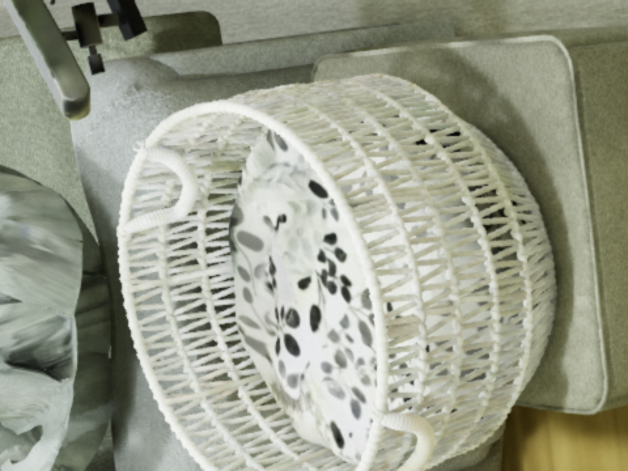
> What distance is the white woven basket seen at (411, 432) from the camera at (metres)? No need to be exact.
2.3 m
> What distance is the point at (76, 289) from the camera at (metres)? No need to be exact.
2.7 m
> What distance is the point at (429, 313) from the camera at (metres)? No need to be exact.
2.3 m
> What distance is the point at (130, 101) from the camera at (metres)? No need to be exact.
2.7 m
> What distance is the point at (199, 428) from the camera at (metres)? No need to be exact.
2.8 m
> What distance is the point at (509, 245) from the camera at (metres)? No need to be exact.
2.4 m
